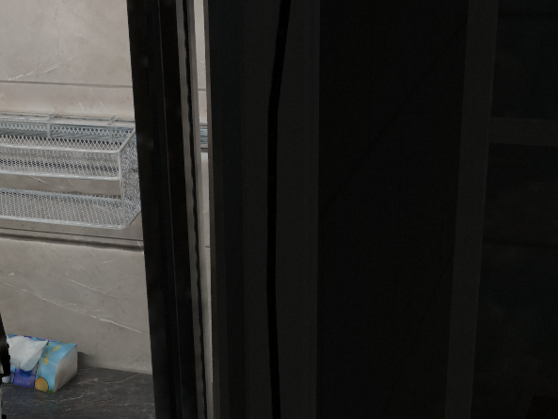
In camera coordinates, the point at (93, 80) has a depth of 188.0 cm.
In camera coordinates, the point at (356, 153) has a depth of 102.6 cm.
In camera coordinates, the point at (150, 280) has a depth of 73.9 cm.
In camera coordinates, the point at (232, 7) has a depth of 70.1 cm.
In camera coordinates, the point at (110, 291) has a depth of 199.8 cm.
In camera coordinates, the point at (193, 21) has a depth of 70.5 cm.
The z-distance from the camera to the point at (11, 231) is 201.7 cm.
